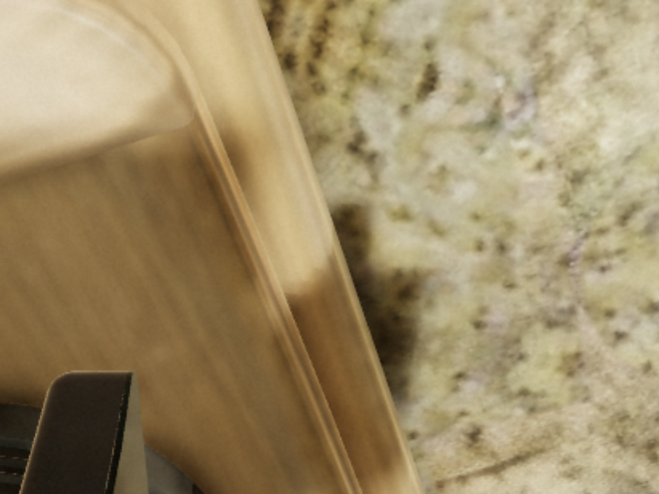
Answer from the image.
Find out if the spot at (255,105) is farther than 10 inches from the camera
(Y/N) N
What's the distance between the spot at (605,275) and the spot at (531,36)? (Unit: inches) 2.5 inches
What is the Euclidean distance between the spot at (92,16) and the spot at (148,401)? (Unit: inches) 3.2 inches
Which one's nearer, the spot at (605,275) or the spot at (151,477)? the spot at (151,477)
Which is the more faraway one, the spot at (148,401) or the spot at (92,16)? the spot at (148,401)
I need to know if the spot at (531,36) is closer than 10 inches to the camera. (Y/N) Y
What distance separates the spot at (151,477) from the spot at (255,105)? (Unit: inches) 3.1 inches
